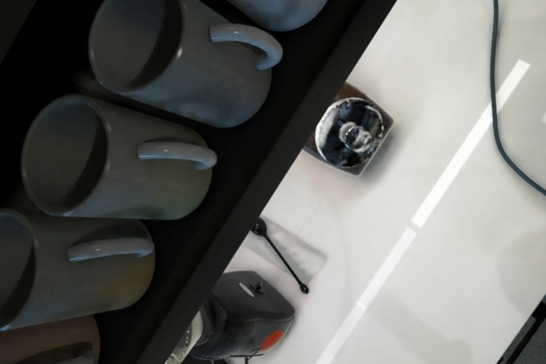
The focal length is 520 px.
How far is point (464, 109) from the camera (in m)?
1.00
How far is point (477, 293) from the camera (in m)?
0.94
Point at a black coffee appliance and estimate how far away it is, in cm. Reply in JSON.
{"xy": [254, 323], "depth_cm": 94.1}
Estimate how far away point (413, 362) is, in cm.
96.3
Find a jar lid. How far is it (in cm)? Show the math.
Location: (334, 139)
Endpoints: (330, 163), (369, 102)
Size in the image = √((369 - 330)² + (163 - 102)²) = 72 px
Actual size ≈ 12.7 cm
Depth = focal length · actual size / size in the image = 520 · 12.7 / 72 = 91.7 cm
